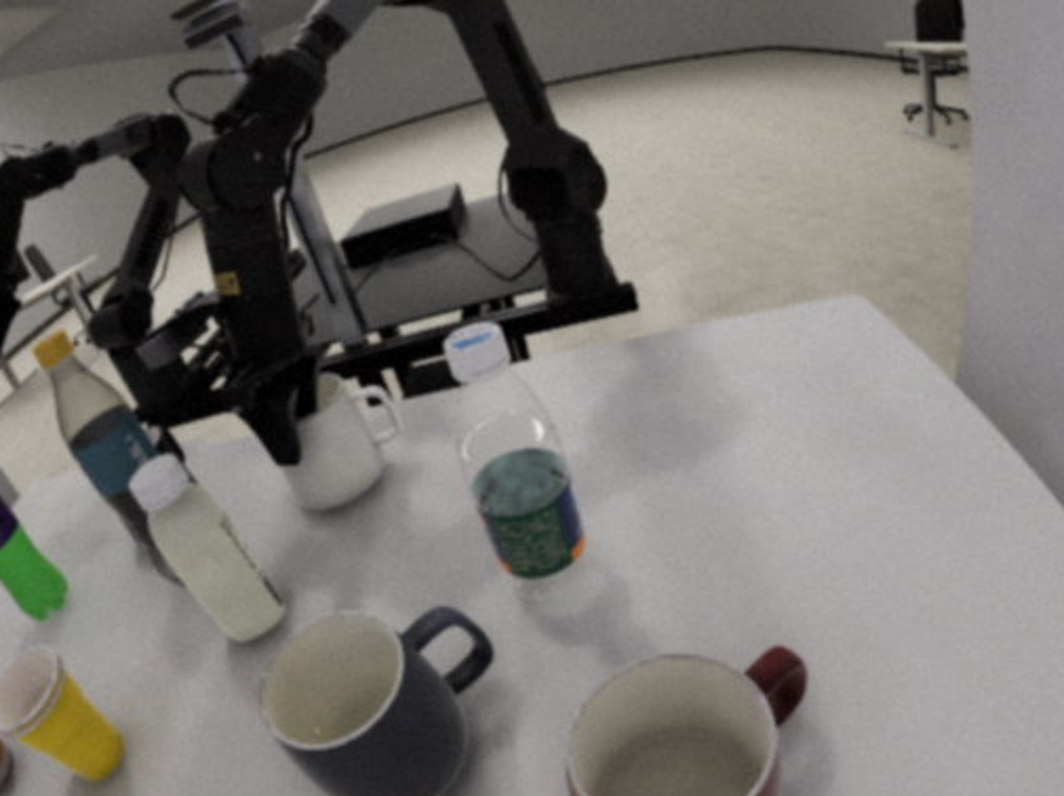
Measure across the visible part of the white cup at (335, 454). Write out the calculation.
True size ≈ 11.5 cm
Edges: (312, 507), (367, 387)
Size in the image = √((367 − 312)² + (507 − 387)²) = 132 px
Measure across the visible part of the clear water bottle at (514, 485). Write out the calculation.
True size ≈ 5.6 cm
Edges: (472, 498), (568, 469)
Size in the image = √((568 − 472)² + (498 − 469)²) = 100 px
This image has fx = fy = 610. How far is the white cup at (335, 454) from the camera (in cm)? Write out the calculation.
Depth = focal length × true size / size in the image = 610 × 11.5 / 132 = 53.1 cm
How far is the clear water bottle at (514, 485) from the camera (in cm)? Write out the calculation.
Depth = focal length × true size / size in the image = 610 × 5.6 / 100 = 34.2 cm
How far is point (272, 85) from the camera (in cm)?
35.6
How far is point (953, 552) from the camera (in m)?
0.31
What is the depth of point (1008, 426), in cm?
42.7
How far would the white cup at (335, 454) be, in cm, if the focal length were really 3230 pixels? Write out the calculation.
Depth = focal length × true size / size in the image = 3230 × 11.5 / 132 = 281.4 cm
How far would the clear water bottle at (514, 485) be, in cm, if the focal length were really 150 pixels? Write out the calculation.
Depth = focal length × true size / size in the image = 150 × 5.6 / 100 = 8.4 cm
